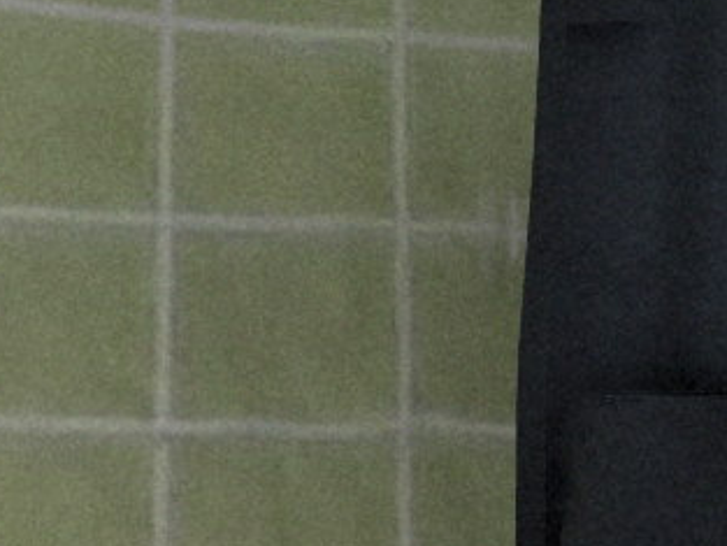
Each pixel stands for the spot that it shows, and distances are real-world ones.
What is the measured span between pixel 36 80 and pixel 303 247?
59mm

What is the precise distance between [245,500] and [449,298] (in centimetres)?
5.8

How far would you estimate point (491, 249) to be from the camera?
38.8 cm

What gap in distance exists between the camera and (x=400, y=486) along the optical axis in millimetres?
374

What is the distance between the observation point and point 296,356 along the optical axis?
0.373 metres

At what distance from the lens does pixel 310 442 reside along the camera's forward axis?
371 millimetres

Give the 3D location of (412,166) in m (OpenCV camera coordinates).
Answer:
(0.010, -0.021, 0.386)

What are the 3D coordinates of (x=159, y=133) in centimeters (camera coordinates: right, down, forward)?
(-3.9, -2.6, 37.3)

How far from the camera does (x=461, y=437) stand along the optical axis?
37.9 cm

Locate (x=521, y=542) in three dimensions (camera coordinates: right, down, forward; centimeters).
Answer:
(0.8, 1.3, 9.4)

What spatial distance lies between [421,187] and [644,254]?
291 millimetres

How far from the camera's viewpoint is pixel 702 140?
0.097m

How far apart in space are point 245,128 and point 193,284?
3.3cm

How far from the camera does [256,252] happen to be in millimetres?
374

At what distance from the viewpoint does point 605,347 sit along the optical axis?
3.72 inches

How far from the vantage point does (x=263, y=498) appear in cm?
36.6
